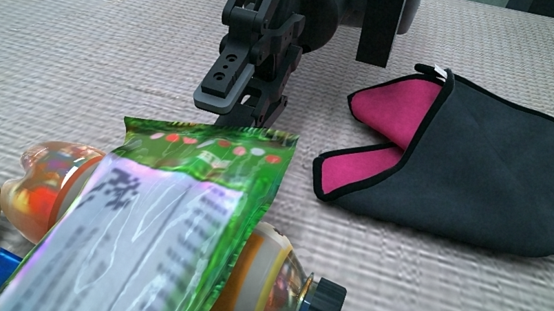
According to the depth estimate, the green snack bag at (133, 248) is eight inches from the camera.
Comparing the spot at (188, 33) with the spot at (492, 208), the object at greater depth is the spot at (188, 33).
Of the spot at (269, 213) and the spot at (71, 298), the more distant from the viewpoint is the spot at (269, 213).
